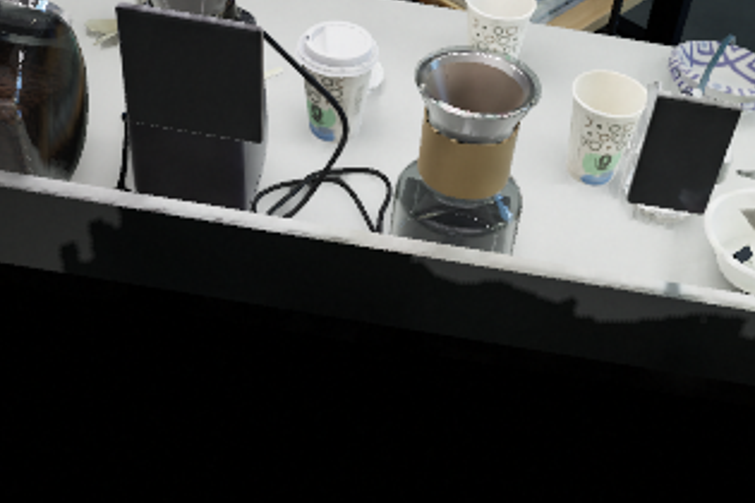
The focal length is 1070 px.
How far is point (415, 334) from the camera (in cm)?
110.6
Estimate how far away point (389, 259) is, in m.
0.999
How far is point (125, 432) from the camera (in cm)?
123.0
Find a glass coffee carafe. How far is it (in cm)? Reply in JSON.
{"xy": [449, 202], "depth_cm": 101.0}
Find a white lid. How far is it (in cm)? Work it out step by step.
Position in the image: (327, 46)
Opposite edges: (295, 49), (376, 49)
Apparent size = 376 - 295 = 81 px
True size ≈ 8.9 cm
Distance = focal length * true size / apparent size = 1070 * 8.9 / 81 = 117.6 cm
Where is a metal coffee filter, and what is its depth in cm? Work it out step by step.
Position in the image: (461, 80)
Opposite edges: (417, 73), (536, 93)
Apparent size = sqrt((536 - 417)^2 + (93 - 73)^2) = 121 px
True size ≈ 10.8 cm
Distance = focal length * true size / apparent size = 1070 * 10.8 / 121 = 95.5 cm
